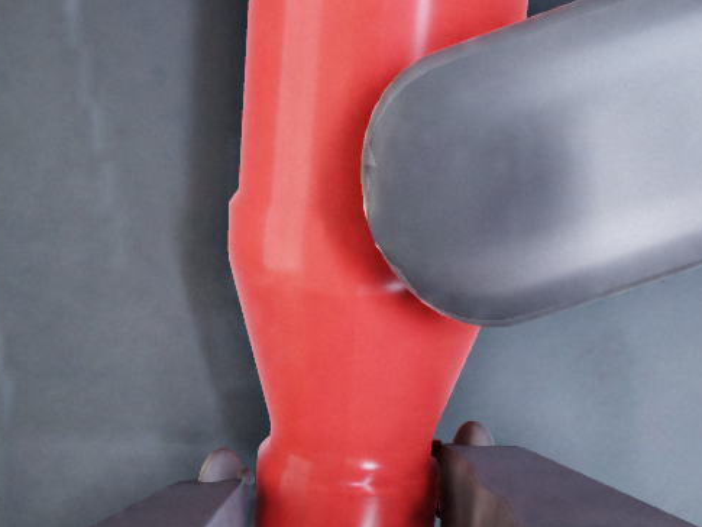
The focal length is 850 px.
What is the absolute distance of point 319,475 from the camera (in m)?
0.08

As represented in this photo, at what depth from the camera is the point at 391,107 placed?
0.210 feet

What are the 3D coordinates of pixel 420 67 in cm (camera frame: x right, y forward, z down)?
(0.5, 6.4, -1.5)

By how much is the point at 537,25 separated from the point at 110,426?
0.240 feet

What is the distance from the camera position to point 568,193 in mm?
63

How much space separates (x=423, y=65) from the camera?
2.51 inches

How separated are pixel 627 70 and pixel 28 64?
0.07m

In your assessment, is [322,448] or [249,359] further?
[249,359]

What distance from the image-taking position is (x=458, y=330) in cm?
8.0

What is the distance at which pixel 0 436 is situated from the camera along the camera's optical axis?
10.7 centimetres

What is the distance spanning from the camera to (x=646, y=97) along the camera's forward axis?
61 millimetres

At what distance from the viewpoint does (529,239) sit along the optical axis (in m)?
0.06

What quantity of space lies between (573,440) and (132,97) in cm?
6.8

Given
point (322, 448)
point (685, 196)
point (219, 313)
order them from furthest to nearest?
point (219, 313), point (322, 448), point (685, 196)

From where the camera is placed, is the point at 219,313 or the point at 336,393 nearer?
the point at 336,393

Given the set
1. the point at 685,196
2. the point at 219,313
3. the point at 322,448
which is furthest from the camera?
the point at 219,313

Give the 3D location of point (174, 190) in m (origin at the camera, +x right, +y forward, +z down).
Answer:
(-0.021, 0.102, -0.009)

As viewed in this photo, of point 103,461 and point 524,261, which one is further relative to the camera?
point 103,461

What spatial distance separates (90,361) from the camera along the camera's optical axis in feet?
0.35

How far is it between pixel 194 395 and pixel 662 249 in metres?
0.06

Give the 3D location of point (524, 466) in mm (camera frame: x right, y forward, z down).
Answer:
(16, 80, 19)

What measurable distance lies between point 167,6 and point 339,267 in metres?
0.04

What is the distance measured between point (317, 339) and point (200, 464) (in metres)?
0.04
